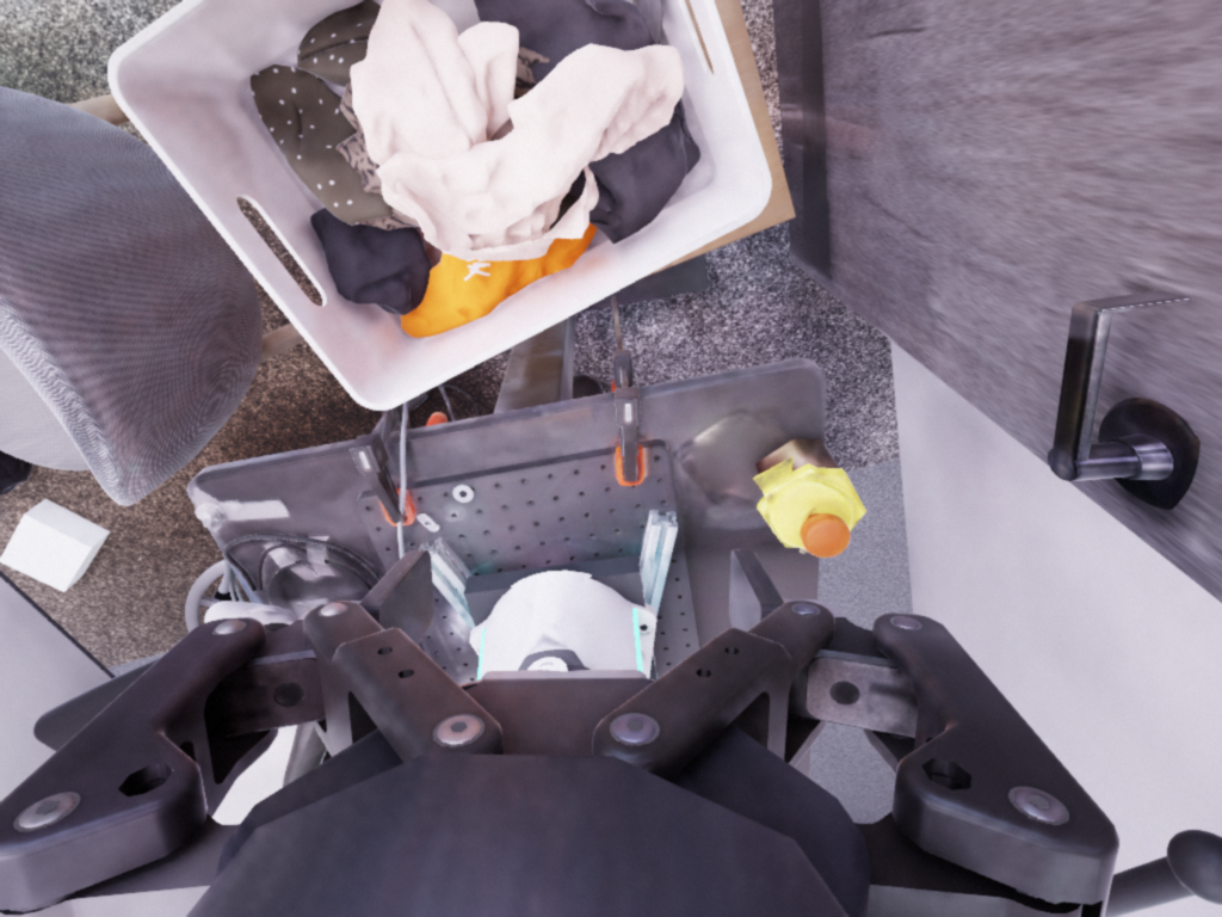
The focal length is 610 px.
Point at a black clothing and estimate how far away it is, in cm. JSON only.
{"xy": [384, 281], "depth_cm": 56.8}
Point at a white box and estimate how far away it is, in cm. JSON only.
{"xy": [53, 551], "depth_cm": 154.9}
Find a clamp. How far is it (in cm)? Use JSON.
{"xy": [623, 377], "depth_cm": 54.8}
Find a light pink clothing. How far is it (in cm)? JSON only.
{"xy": [446, 94], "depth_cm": 43.4}
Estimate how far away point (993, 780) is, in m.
0.080
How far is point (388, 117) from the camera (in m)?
0.437
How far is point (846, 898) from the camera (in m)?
0.069
